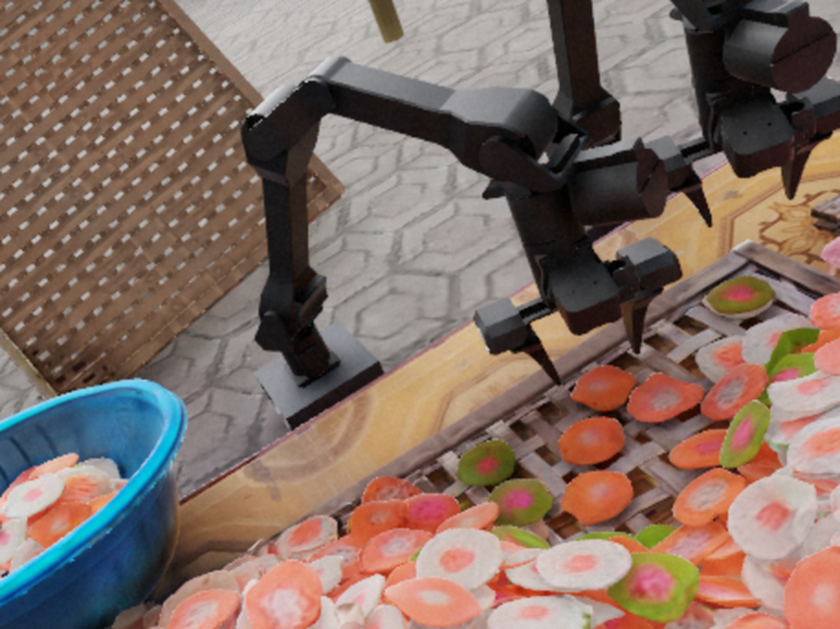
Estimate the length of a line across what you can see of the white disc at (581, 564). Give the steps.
Real size ≈ 6.7 cm
Endpoints: (537, 569), (632, 560)
Size in pixels = √((632 − 537)² + (569 − 560)²) = 95 px
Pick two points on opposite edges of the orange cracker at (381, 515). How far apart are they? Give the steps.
Real size ≈ 6.5 cm
Endpoints: (346, 534), (407, 503)
Size in pixels = √((407 − 346)² + (534 − 503)²) = 68 px
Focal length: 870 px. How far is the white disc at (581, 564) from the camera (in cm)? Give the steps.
Distance from the camera = focal length × real size ÷ size in pixels = 870 × 6.7 ÷ 95 = 61.4 cm
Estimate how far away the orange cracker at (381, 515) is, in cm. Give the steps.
Distance from the camera = focal length × real size ÷ size in pixels = 870 × 6.5 ÷ 68 = 83.2 cm
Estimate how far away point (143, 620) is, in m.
0.802
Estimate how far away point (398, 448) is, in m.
0.964
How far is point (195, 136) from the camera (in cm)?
151.1
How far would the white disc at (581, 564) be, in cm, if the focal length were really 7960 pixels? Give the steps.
Distance from the camera = focal length × real size ÷ size in pixels = 7960 × 6.7 ÷ 95 = 561.4 cm
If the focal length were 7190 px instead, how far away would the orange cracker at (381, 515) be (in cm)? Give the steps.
Distance from the camera = focal length × real size ÷ size in pixels = 7190 × 6.5 ÷ 68 = 687.3 cm
